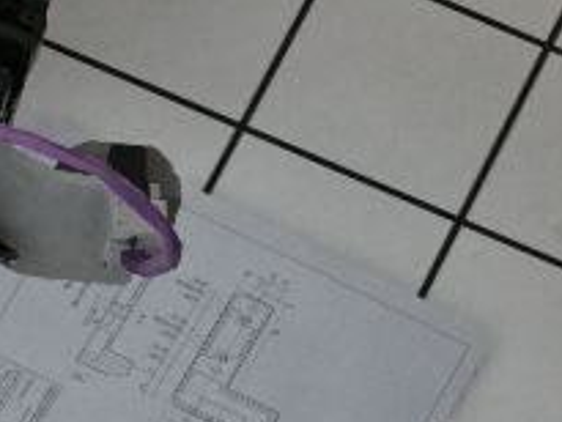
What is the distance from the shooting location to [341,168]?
2.774 meters

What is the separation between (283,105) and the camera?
2.788m

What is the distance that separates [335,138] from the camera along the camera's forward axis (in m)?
2.782

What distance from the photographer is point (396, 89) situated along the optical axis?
9.185ft

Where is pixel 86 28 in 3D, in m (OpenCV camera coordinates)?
(-0.082, -0.077, 2.796)

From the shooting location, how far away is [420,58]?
281.0cm

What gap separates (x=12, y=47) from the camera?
224.8 cm

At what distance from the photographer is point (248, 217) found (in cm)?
275.0

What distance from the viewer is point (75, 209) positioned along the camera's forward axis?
2266mm

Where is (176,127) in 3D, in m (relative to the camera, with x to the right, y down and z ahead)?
(-0.044, -0.035, 2.775)

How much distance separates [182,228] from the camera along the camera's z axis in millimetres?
2742

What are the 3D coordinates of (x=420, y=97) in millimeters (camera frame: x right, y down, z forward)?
(59, -48, 2799)
